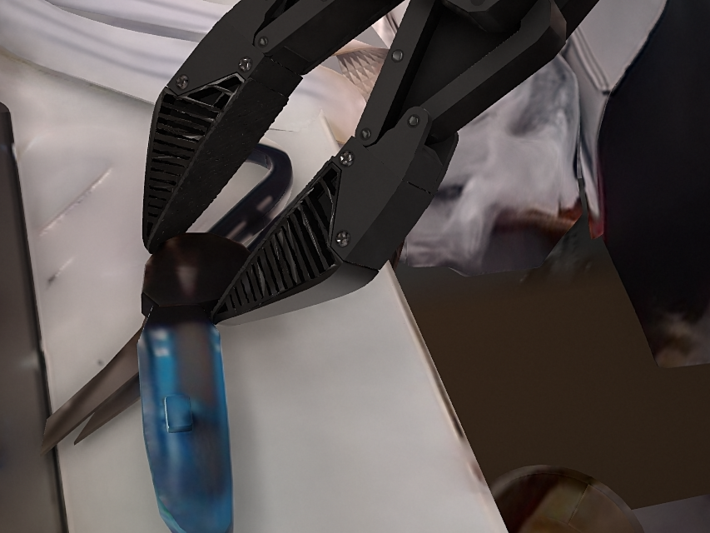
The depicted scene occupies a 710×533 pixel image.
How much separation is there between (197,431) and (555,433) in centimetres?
84.4

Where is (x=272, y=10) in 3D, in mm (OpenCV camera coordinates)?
(-27, -83, 350)

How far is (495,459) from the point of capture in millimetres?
1120

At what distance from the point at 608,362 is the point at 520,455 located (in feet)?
0.504

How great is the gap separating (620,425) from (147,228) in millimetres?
868

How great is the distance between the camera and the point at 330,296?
0.349 m

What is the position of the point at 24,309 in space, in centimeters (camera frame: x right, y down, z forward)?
(-12.1, 1.6, 39.4)

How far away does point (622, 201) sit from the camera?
2.739 feet

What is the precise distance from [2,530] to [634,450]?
96.4 centimetres

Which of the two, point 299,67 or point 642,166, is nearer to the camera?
point 299,67

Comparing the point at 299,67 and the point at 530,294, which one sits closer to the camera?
the point at 299,67

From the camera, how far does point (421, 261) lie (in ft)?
2.393

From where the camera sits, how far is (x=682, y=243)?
33.96 inches

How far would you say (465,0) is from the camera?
0.996ft

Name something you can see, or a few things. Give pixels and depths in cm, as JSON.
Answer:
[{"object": "black scissors", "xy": [98, 394], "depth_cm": 36.5}]

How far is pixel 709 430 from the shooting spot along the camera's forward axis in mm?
1209

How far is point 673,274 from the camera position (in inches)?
34.00
